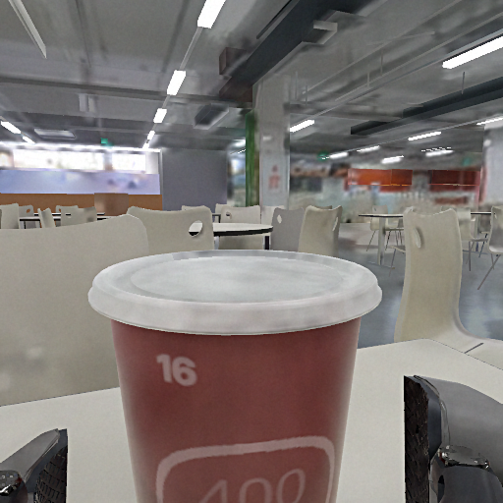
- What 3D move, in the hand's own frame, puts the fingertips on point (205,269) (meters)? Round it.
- 0.01 meters left / 0.06 meters up / 0.01 meters forward.
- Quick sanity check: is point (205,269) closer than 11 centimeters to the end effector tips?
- Yes.
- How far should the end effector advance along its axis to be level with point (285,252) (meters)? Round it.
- 0.04 meters.
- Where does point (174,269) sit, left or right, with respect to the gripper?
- Left.
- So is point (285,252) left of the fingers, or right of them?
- Right.
